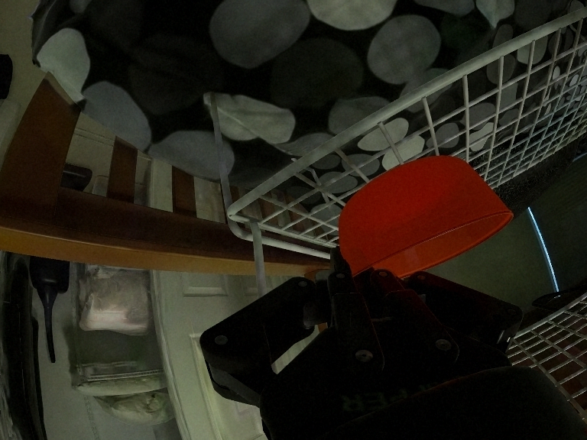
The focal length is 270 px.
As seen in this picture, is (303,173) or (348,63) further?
(303,173)

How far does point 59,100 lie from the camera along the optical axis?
0.703ft

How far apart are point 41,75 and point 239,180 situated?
1.122m

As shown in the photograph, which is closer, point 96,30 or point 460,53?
point 96,30

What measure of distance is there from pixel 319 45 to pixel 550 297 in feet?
1.610

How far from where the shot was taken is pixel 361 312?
3.31 inches

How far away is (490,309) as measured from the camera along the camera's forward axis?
82mm

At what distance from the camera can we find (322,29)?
221 millimetres

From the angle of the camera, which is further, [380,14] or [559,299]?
[559,299]

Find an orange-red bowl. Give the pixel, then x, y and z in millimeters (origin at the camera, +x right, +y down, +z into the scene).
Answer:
(431, 202), at (62, -8, 108)

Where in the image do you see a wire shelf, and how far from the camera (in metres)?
(563, 351), 0.119 metres

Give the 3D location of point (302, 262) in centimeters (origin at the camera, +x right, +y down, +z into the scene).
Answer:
(1.6, 7.9, 49.0)

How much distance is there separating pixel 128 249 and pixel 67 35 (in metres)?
0.274

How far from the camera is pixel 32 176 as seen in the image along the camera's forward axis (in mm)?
171

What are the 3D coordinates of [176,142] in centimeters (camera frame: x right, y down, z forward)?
(-14.3, -9.4, 29.2)

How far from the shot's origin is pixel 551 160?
0.459 m

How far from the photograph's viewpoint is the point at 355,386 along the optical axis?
0.061 meters

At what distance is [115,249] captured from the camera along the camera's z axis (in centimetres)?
22.4

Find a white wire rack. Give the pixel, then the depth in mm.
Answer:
(526, 39), 76 mm

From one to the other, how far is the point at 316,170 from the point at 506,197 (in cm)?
53.7
